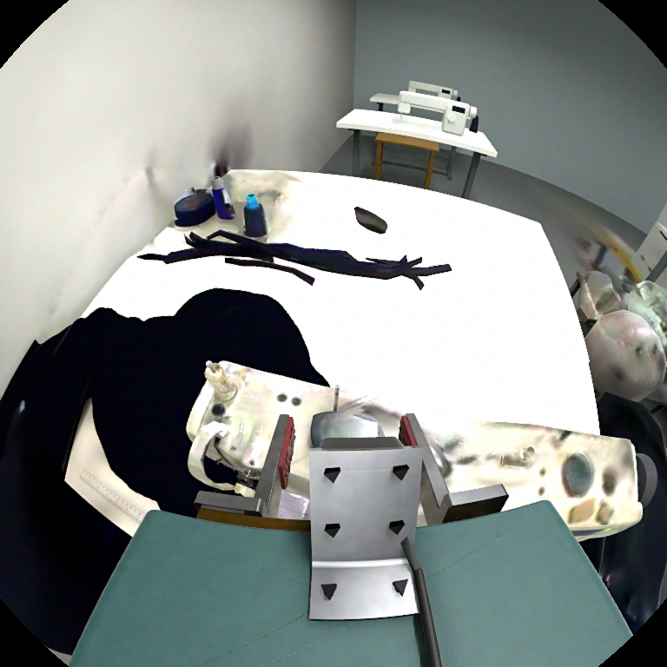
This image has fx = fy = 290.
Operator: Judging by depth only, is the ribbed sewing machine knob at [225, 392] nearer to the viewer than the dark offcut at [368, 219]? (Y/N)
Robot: Y
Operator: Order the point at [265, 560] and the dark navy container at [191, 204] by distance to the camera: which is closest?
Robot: Comparing the point at [265, 560] and the dark navy container at [191, 204], the smaller distance from the camera belongs to the point at [265, 560].
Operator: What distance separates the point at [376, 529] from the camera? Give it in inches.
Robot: From where the picture was taken, the point at [376, 529] is about 2.5 inches away.
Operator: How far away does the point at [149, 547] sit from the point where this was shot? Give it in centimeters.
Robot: The point at [149, 547] sits 6.0 centimeters from the camera.
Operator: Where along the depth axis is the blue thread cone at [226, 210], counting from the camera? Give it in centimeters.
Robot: The blue thread cone at [226, 210] has a depth from the camera of 72.8 centimeters.
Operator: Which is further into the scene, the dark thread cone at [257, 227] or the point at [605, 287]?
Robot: Comparing the point at [605, 287] and the dark thread cone at [257, 227], the more distant object is the point at [605, 287].
